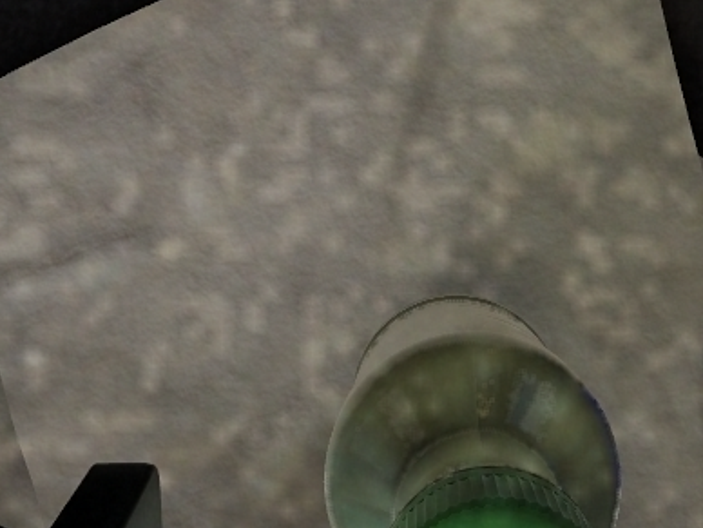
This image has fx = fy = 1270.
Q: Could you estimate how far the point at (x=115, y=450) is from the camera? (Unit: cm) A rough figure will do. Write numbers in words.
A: thirty centimetres
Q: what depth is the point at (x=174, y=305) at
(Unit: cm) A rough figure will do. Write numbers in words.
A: thirty centimetres
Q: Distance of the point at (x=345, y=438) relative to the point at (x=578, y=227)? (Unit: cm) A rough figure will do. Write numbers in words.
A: twelve centimetres
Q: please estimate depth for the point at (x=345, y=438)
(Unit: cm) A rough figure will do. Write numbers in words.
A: nineteen centimetres
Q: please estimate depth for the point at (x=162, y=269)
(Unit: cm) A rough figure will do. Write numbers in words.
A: thirty centimetres
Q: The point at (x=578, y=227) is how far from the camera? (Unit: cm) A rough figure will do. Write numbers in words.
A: twenty-nine centimetres
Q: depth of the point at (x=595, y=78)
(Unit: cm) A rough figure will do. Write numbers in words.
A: twenty-nine centimetres
